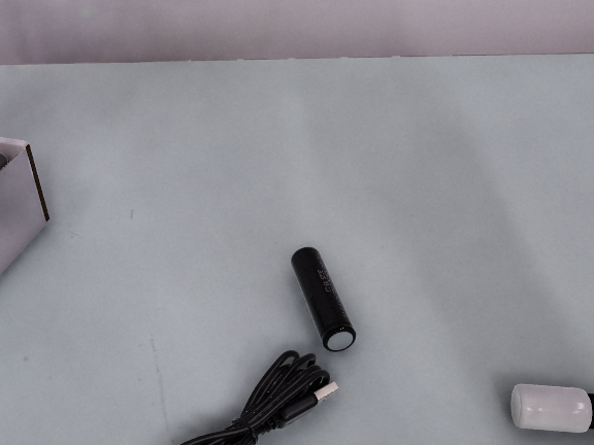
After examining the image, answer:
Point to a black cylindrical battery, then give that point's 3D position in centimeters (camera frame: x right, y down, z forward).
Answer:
(317,273), at (1.1, 2.8, 36.4)

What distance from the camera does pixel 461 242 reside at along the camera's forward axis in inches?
16.33

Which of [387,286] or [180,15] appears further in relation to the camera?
[180,15]

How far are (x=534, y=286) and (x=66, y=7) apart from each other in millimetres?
489

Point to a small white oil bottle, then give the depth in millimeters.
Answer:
(561, 415), 296 millimeters

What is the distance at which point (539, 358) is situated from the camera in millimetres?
342

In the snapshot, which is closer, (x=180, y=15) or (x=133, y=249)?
(x=133, y=249)

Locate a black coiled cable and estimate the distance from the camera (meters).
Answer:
(281, 408), 0.295 meters

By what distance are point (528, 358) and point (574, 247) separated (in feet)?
0.340

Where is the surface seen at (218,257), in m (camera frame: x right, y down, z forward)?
(-0.049, 0.021, 0.402)

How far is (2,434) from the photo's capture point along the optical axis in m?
0.304

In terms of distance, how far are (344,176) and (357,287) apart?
114 mm

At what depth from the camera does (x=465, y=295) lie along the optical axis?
37.8cm

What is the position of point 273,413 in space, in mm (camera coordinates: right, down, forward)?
(-11, 89, 303)

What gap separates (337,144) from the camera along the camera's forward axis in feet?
1.655

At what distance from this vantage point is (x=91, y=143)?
0.504 m

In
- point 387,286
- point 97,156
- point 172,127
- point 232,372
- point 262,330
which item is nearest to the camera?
point 232,372

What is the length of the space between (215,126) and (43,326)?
228 millimetres

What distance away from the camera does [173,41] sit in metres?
0.642

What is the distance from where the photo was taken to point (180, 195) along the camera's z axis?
452 millimetres
